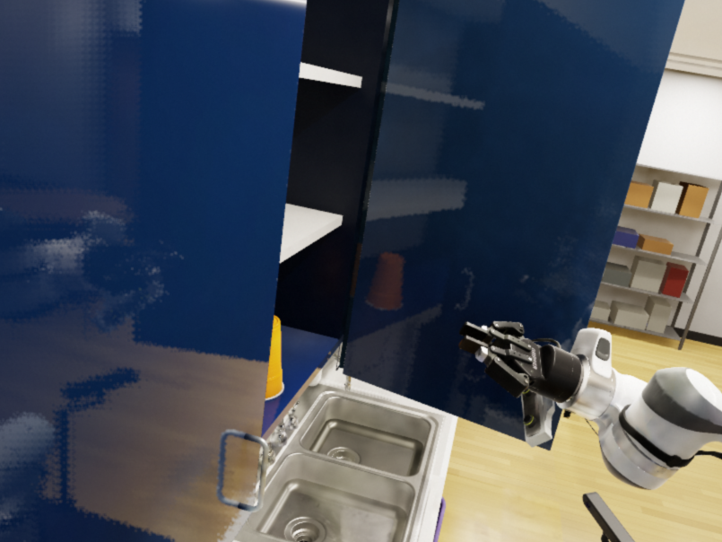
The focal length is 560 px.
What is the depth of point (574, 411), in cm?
81.1
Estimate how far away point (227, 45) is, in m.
0.430
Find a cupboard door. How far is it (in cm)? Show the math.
Location: (507, 65)
Edge pixels: (381, 119), (626, 192)
Size in pixels = sqrt((626 - 381)^2 + (192 - 119)^2) = 256 px
Real size: about 43.1 cm
Depth = focal length * real size / size in pixels = 560 * 43.1 / 256 = 94.3 cm
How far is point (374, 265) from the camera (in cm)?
105.9
